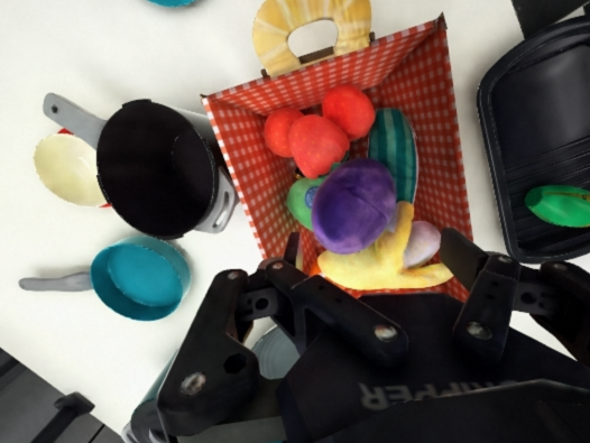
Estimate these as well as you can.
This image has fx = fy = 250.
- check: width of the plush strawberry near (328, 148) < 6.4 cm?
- yes
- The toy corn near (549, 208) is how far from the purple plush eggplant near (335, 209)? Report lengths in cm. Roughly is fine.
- 25 cm
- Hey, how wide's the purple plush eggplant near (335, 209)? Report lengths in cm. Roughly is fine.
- 8 cm
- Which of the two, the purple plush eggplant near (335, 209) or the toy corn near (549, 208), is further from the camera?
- the toy corn
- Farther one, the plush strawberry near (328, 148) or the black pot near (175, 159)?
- the black pot
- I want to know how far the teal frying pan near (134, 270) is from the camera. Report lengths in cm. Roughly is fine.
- 34 cm
